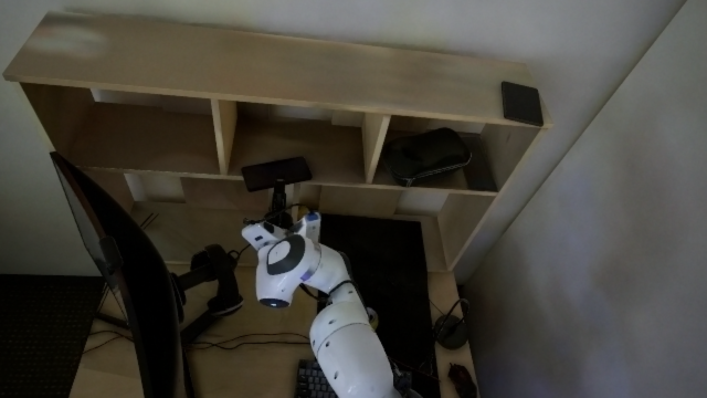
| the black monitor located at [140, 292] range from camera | 0.89 m |
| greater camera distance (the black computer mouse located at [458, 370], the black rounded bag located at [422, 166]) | The black computer mouse |
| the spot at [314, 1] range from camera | 1.09 m |
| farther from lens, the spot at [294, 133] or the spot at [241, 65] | The spot at [294, 133] |
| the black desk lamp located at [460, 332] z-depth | 1.50 m |
